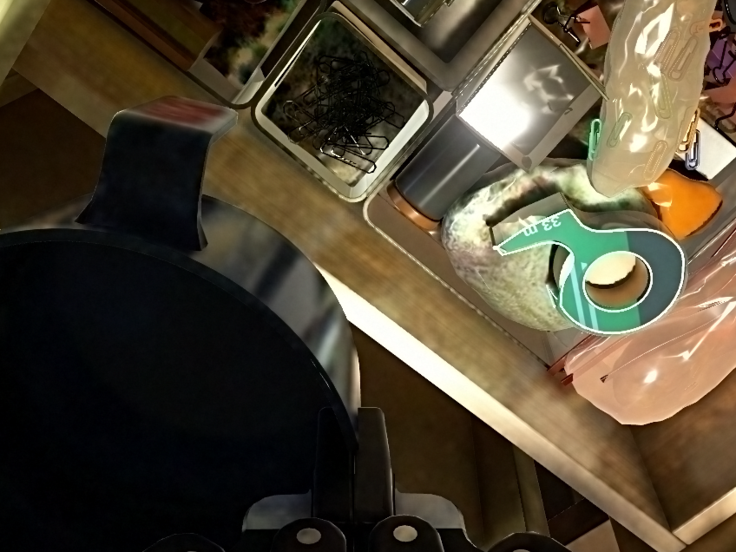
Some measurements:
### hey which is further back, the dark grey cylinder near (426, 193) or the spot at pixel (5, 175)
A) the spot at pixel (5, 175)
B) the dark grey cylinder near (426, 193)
B

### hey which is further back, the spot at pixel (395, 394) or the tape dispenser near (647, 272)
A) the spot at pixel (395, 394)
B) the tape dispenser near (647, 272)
A

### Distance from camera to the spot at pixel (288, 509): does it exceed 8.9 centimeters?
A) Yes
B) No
A

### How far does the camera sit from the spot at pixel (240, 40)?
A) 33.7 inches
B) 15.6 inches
B

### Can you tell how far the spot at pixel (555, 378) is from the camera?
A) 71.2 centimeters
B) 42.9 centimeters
B

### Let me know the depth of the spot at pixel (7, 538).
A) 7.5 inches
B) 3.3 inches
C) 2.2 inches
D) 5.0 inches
A

